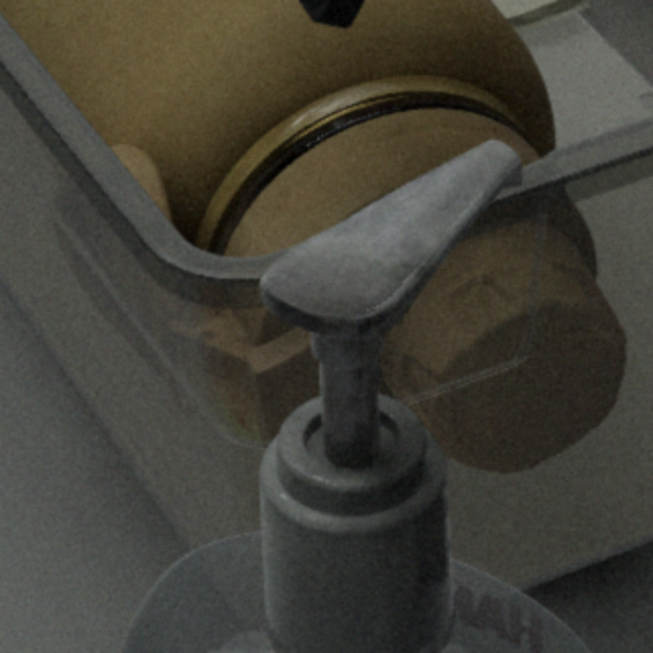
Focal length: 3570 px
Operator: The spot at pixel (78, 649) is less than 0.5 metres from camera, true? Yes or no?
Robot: no
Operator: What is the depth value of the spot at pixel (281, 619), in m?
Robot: Estimated at 0.499 metres.
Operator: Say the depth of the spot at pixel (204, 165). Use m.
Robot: About 0.654 metres.
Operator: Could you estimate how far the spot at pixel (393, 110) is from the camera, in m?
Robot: The depth is 0.649 metres.
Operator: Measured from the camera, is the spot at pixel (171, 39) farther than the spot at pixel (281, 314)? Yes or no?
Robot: yes
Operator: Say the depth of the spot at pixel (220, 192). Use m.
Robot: About 0.655 metres.
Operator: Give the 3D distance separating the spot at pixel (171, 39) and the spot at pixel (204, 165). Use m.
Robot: Close to 0.027 metres.
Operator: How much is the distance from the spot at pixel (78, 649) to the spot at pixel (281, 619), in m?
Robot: Straight line: 0.169 metres.
